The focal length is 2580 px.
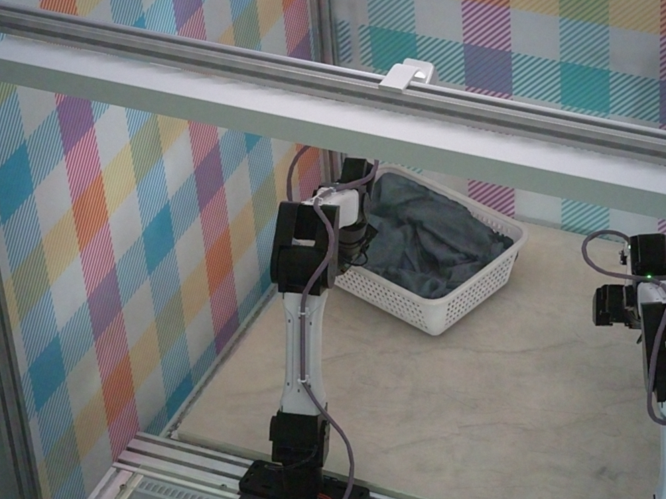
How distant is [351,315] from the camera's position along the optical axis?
14.325ft

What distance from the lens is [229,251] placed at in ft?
14.272

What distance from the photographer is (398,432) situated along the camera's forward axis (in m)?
4.123

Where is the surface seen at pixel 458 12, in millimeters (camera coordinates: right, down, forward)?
(211, -401, 4358)

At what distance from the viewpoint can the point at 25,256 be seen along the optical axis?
12.156ft

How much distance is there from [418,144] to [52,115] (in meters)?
0.784

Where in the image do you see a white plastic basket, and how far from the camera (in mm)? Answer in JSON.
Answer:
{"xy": [435, 327], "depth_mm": 4282}

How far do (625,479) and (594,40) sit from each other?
754 millimetres

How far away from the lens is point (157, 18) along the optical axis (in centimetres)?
392.7

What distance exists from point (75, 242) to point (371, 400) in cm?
62.4

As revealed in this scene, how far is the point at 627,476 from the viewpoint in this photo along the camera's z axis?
4.005 metres

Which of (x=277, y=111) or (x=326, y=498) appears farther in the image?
(x=326, y=498)

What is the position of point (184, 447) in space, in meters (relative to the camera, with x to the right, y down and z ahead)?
(-0.238, 0.317, 4.132)

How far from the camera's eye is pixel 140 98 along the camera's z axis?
127.62 inches

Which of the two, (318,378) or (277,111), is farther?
(318,378)

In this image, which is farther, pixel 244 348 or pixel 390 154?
pixel 244 348

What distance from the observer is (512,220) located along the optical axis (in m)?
4.365

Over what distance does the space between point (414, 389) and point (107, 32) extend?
1.134 m
